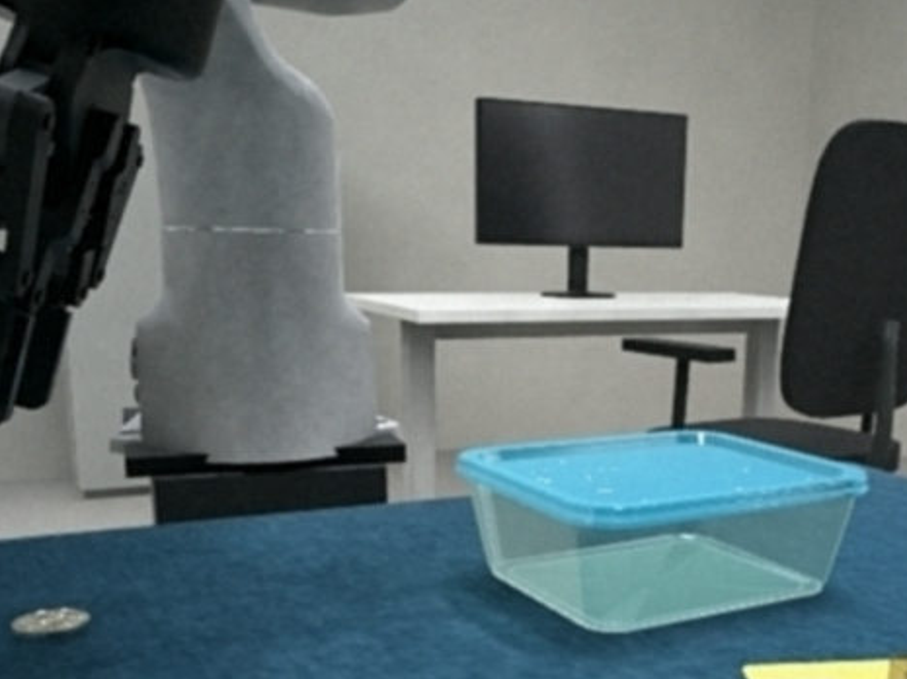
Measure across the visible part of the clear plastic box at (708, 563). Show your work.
Real span ~ 14.4 cm
Opposite edges: (485, 553), (830, 569)
Span in the image = sqrt((830 - 485)**2 + (569 - 553)**2) = 345 px
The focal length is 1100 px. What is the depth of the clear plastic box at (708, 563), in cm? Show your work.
Distance = focal length * real span / span in the image = 1100 * 14.4 / 345 = 45.9 cm
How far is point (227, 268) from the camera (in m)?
0.663
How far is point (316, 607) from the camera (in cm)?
43.5
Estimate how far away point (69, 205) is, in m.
0.341
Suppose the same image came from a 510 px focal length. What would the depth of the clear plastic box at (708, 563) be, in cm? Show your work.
Distance = focal length * real span / span in the image = 510 * 14.4 / 345 = 21.3 cm
